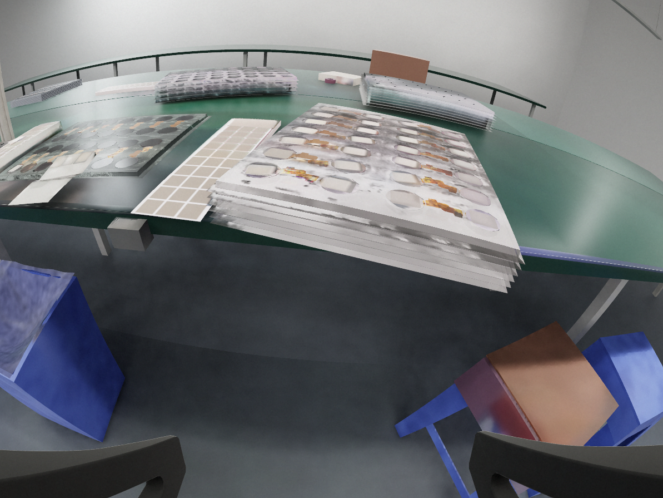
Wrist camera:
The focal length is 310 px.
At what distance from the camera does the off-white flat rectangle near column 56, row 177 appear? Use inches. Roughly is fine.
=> 13
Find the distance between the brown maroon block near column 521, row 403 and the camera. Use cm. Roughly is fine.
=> 46
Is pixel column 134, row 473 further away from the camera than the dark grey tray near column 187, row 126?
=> nope
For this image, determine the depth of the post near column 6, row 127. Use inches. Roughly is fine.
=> 19
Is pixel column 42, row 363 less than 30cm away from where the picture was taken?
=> nope
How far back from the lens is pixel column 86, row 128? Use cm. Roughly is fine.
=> 56
